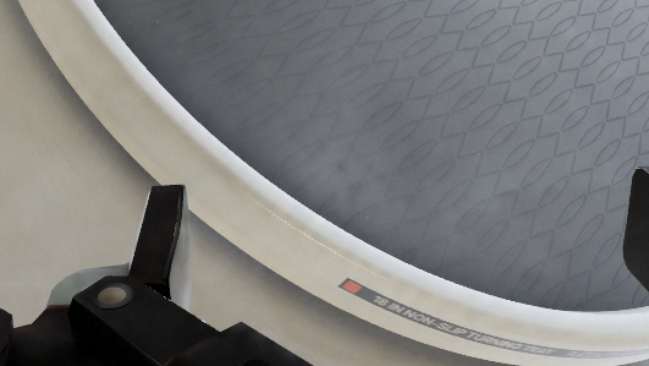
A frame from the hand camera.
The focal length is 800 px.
Find the depth of the surface at (x=289, y=242).
Options: 262 mm | 536 mm
262 mm
Checking: how far is the surface at (x=579, y=89) from the surface at (x=639, y=233)?
Options: 236 mm | 363 mm | 556 mm | 154 mm
236 mm
Let me know the depth of the surface at (x=639, y=233).
Options: 52 mm | 160 mm | 91 mm
160 mm
The surface at (x=234, y=147): less than 100 mm from camera?
Options: Yes | No
No
How far from the camera would you say the surface at (x=579, y=89) is?
Options: 188 mm | 383 mm
383 mm
